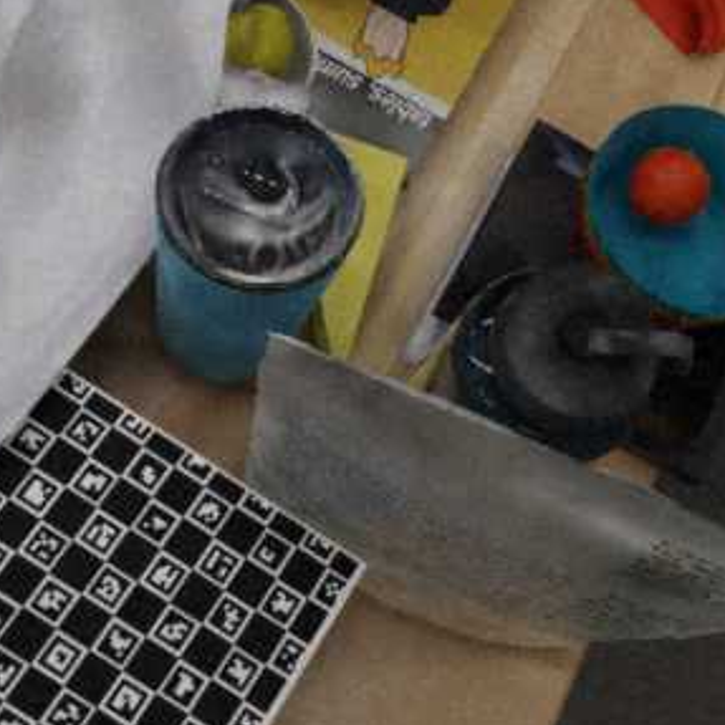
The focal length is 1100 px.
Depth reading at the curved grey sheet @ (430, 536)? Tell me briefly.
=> Depth: 467 millimeters.
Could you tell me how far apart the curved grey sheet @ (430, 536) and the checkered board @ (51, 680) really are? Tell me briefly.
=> Around 169 millimeters, point to point.
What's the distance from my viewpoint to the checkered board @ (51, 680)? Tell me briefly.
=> 480 millimeters from the camera.
